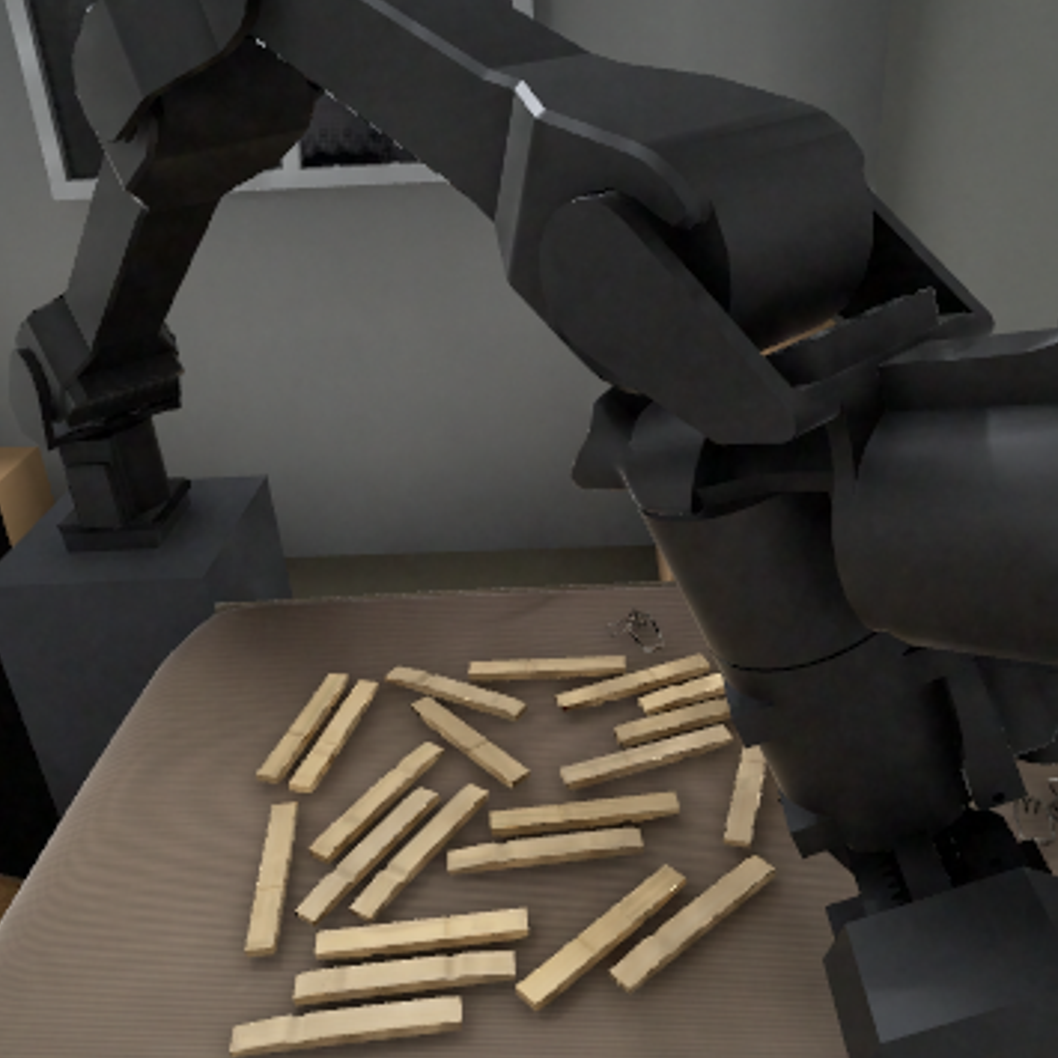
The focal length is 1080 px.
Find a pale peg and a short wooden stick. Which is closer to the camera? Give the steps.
Pale peg: pixel (609, 686), depth ≈ 49.7 cm
Short wooden stick: pixel (490, 922), depth ≈ 38.1 cm
Comparison: 38.1 < 49.7
Closer to the camera: short wooden stick
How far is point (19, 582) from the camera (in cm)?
64.4
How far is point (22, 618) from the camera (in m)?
0.65
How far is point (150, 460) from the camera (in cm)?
66.7
